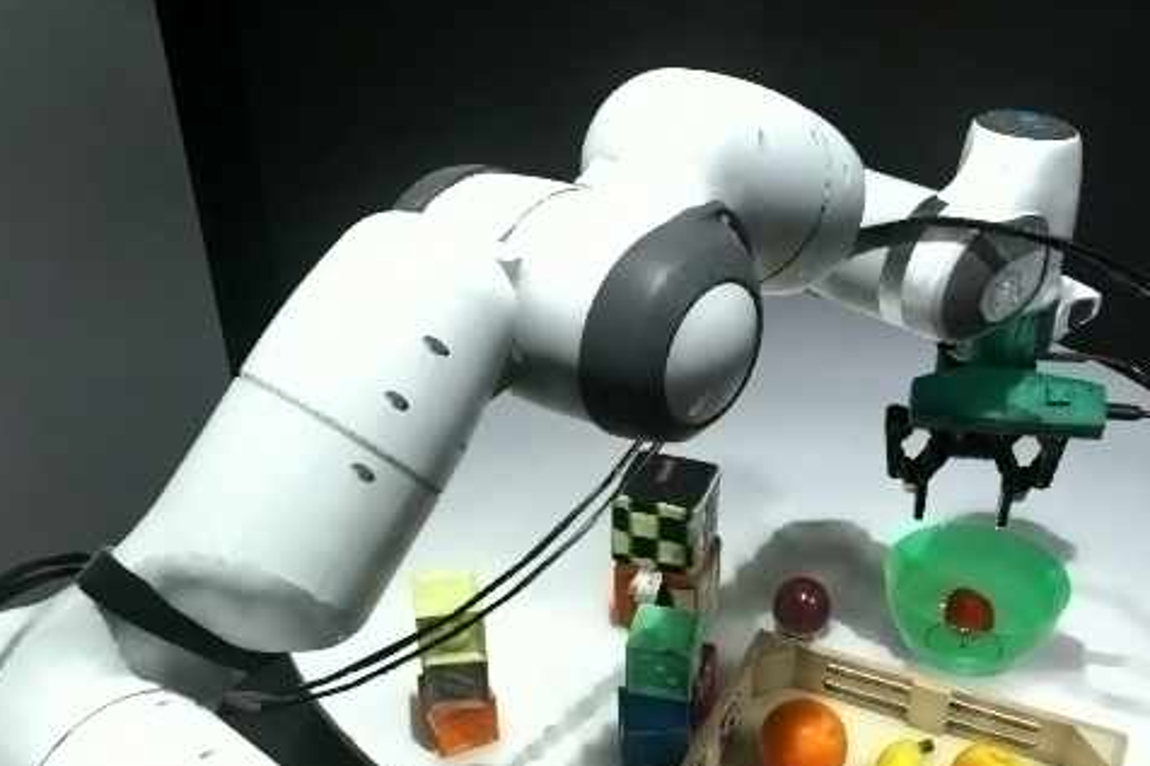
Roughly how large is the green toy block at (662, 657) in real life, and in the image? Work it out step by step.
Physical span: about 7.5 cm
Opposite edges: (657, 695), (669, 606)
Span in the image = sqrt((669 - 657)^2 + (695 - 606)^2) = 90 px
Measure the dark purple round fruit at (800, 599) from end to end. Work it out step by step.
Physical span: about 5.4 cm
Opposite edges: (800, 578), (800, 637)
Span in the image = 637 - 578 = 59 px
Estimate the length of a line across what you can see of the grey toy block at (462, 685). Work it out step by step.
Physical span: about 5.1 cm
Opposite edges: (425, 689), (487, 683)
Span in the image = sqrt((487 - 425)^2 + (689 - 683)^2) = 62 px
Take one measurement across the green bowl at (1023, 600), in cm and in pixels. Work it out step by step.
Physical span: about 14.9 cm
Opposite edges: (889, 600), (1070, 600)
Span in the image = 1070 - 889 = 181 px
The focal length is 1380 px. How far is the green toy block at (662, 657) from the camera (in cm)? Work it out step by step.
Depth = focal length * physical span / span in the image = 1380 * 7.5 / 90 = 115.0 cm
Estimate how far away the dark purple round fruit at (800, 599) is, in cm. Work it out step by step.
Depth = focal length * physical span / span in the image = 1380 * 5.4 / 59 = 126.3 cm
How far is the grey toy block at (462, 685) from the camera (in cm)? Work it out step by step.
Depth = focal length * physical span / span in the image = 1380 * 5.1 / 62 = 113.5 cm
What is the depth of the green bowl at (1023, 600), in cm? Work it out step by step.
Depth = focal length * physical span / span in the image = 1380 * 14.9 / 181 = 113.6 cm
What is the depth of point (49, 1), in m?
1.789
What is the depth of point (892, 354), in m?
1.654
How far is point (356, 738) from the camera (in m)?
1.209
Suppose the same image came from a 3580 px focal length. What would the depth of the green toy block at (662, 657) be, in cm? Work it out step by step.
Depth = focal length * physical span / span in the image = 3580 * 7.5 / 90 = 298.3 cm
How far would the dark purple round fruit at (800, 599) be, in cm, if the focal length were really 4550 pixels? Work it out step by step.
Depth = focal length * physical span / span in the image = 4550 * 5.4 / 59 = 416.4 cm
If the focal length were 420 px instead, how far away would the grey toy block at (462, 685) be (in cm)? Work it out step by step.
Depth = focal length * physical span / span in the image = 420 * 5.1 / 62 = 34.5 cm
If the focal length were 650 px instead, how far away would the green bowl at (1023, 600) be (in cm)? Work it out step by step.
Depth = focal length * physical span / span in the image = 650 * 14.9 / 181 = 53.5 cm
